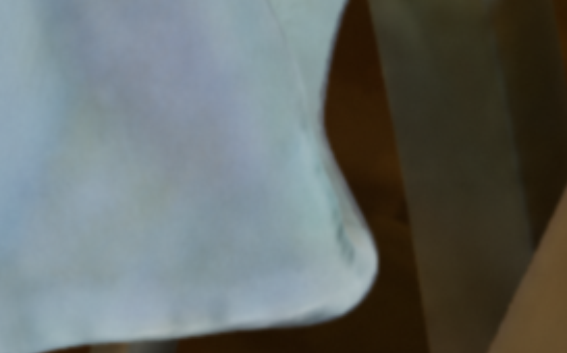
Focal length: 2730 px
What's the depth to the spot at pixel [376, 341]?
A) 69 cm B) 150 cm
B) 150 cm
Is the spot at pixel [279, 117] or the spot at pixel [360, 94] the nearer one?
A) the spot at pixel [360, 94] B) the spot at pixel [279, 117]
B) the spot at pixel [279, 117]
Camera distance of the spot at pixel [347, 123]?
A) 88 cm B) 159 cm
B) 159 cm
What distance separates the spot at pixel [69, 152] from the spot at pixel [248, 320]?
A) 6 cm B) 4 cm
A) 6 cm
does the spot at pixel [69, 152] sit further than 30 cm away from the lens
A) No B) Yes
B) Yes
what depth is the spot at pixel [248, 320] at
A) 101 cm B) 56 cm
B) 56 cm
